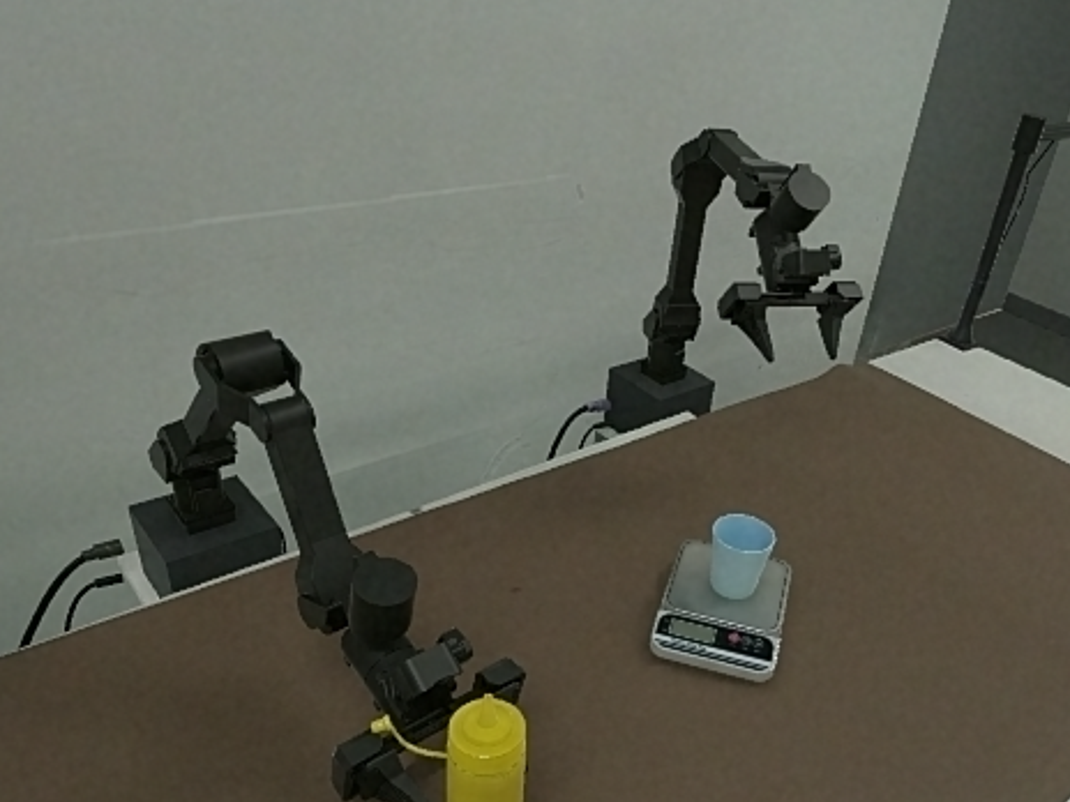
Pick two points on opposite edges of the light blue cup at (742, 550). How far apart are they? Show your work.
Actual size: about 10.5 cm
Edges: (740, 599), (744, 513)
Size in the image = sqrt((744 - 740)^2 + (599 - 513)^2) = 86 px
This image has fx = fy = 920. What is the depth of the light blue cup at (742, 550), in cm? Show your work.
Distance from the camera = focal length * actual size / size in the image = 920 * 10.5 / 86 = 112.3 cm
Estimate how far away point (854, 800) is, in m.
0.939
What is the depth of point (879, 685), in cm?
108.3
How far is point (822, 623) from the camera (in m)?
1.165
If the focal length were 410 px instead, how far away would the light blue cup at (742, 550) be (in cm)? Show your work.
Distance from the camera = focal length * actual size / size in the image = 410 * 10.5 / 86 = 50.1 cm
